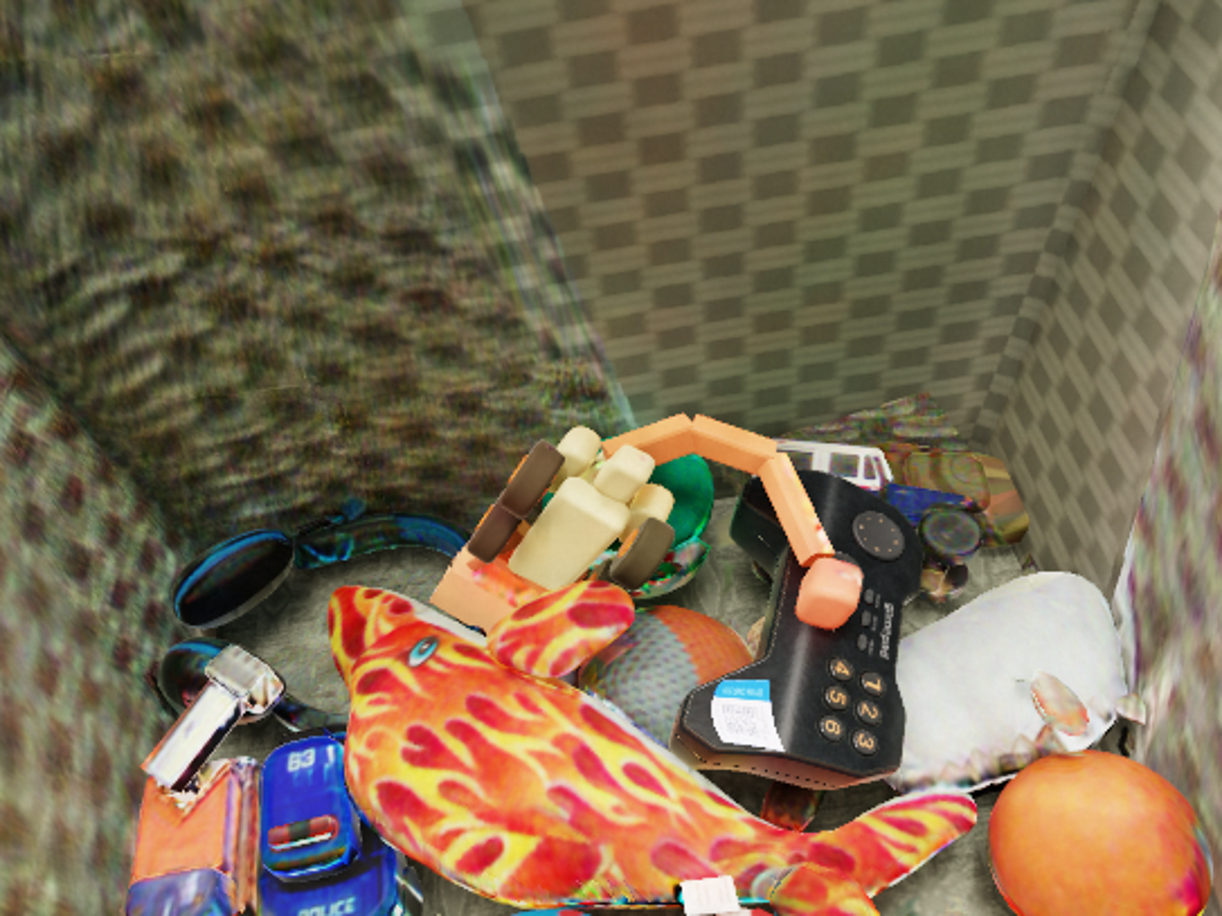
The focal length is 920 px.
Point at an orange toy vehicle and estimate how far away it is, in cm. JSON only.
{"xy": [212, 869], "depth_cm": 37.6}
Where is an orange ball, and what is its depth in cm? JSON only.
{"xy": [1101, 822], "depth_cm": 32.7}
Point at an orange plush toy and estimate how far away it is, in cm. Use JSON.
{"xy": [482, 788], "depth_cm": 33.9}
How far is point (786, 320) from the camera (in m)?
0.435
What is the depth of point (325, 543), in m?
0.502
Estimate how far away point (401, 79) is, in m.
0.335
